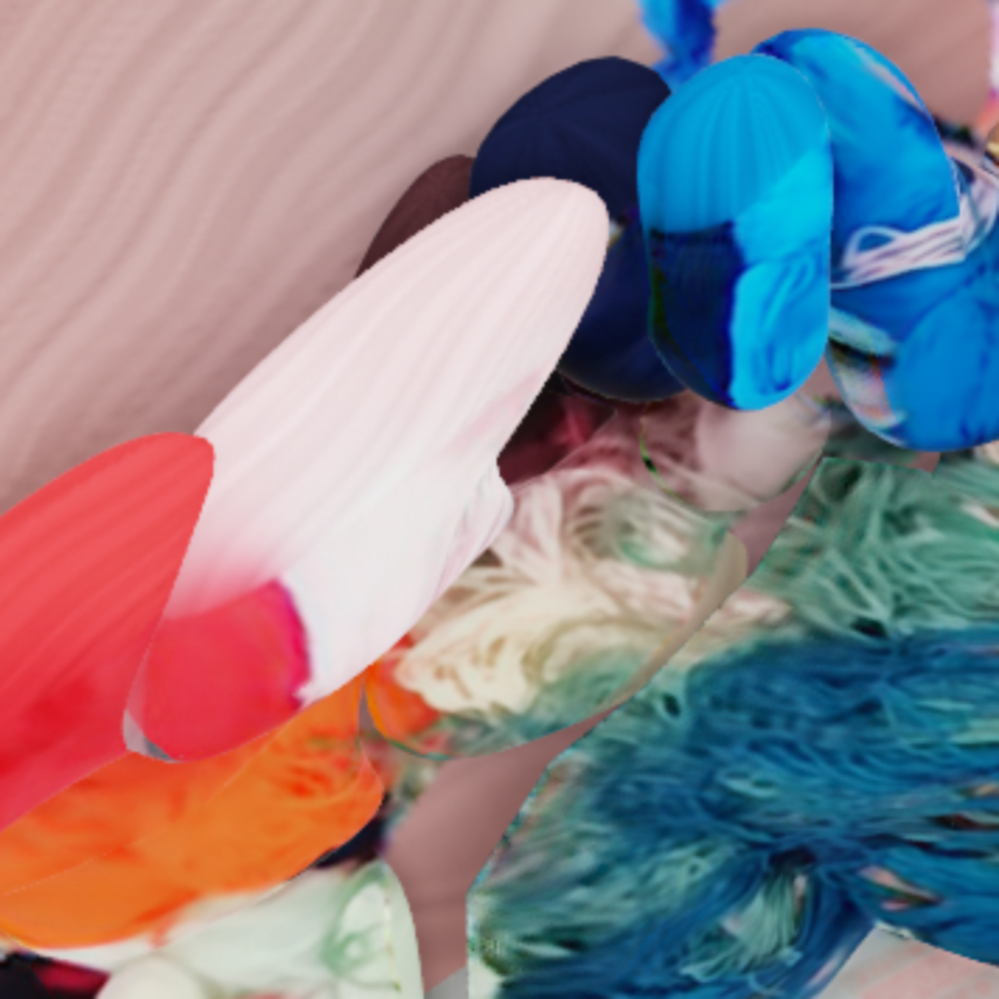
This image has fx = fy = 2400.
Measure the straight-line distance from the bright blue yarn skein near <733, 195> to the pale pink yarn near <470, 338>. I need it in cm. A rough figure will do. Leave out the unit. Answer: 10
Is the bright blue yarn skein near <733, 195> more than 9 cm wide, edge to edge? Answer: nope
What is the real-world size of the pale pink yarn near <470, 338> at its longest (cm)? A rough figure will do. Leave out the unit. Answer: 21
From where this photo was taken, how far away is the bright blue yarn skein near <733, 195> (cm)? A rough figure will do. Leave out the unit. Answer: 74
